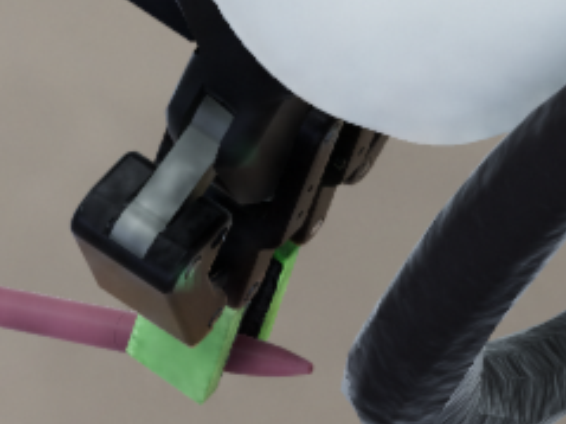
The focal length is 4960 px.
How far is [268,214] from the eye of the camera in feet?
3.600

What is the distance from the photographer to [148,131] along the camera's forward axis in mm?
1331

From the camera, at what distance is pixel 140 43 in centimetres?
134.6

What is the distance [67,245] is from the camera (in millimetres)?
1313

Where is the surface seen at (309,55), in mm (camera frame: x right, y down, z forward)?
(5, -27, 865)

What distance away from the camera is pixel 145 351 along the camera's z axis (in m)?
1.155

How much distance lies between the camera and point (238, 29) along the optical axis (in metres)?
0.883

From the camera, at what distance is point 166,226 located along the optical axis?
1060 millimetres

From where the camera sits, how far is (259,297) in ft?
3.786

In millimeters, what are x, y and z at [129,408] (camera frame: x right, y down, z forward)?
(-40, 51, 1286)

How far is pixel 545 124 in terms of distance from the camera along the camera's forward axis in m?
0.806
